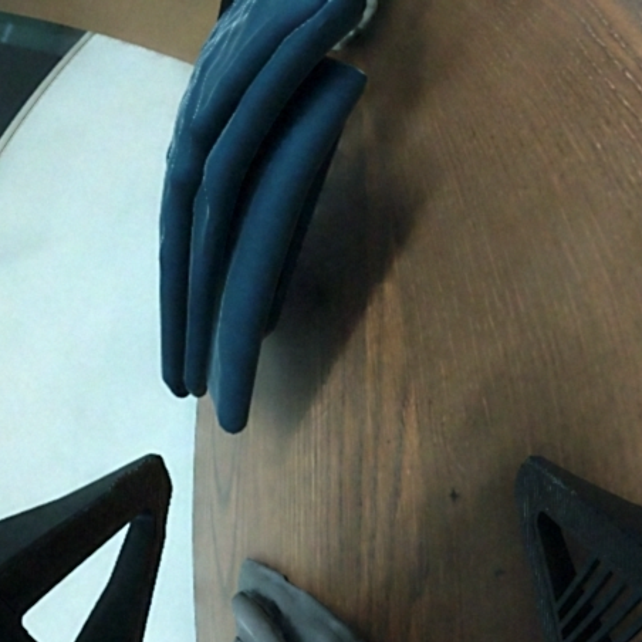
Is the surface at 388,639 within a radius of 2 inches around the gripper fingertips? no
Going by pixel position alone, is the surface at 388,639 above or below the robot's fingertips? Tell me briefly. The surface at 388,639 appears below the robot's fingertips in the shot.
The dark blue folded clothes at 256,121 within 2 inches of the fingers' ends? no
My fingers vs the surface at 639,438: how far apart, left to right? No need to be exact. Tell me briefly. 4 inches right, roughly.
